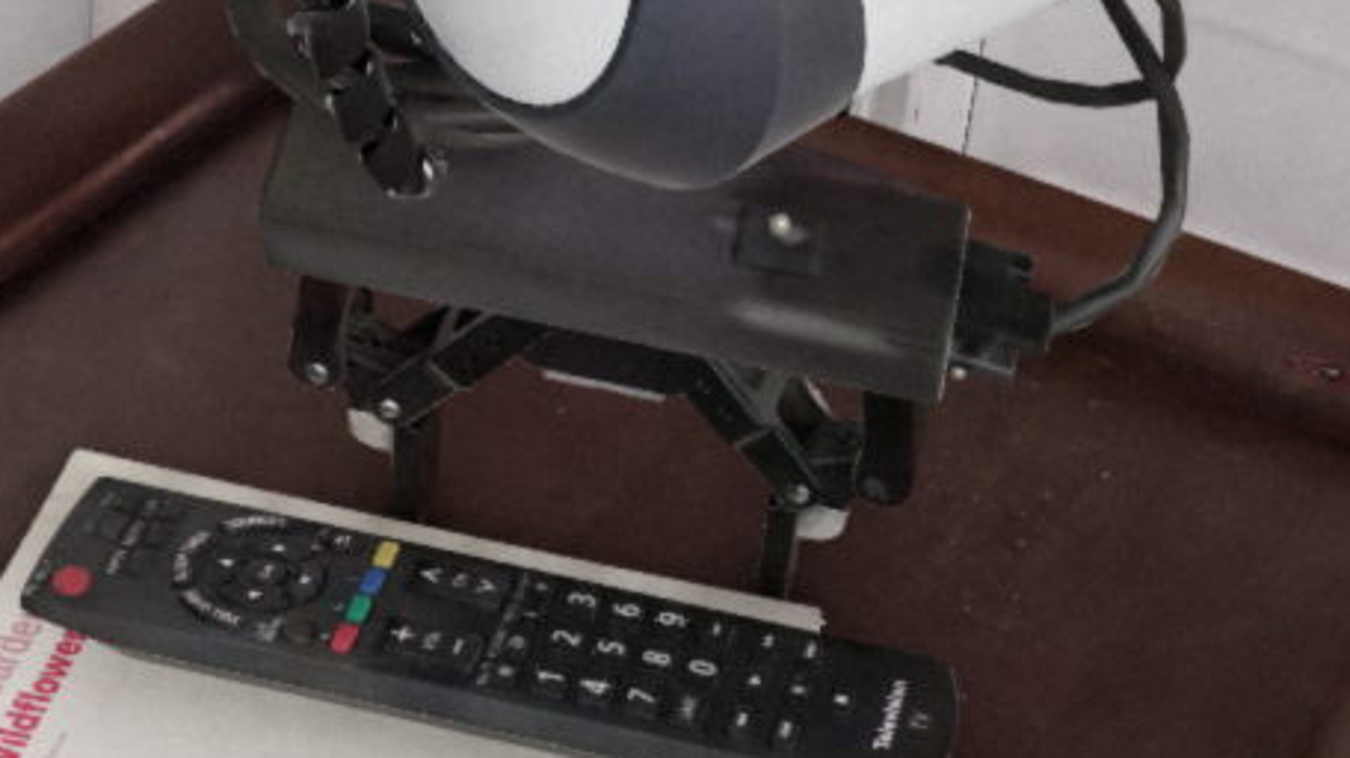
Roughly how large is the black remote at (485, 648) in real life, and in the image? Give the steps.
Real size: about 21.0 cm
Endpoints: (43, 550), (952, 752)
Apparent size = sqrt((952 - 43)^2 + (752 - 550)^2) = 931 px
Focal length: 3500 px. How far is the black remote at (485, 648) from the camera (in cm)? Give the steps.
Depth = focal length * real size / apparent size = 3500 * 21.0 / 931 = 78.9 cm
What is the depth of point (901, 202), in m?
0.701
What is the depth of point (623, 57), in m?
0.572
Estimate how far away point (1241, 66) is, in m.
2.188
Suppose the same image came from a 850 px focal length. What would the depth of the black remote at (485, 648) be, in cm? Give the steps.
Depth = focal length * real size / apparent size = 850 * 21.0 / 931 = 19.2 cm
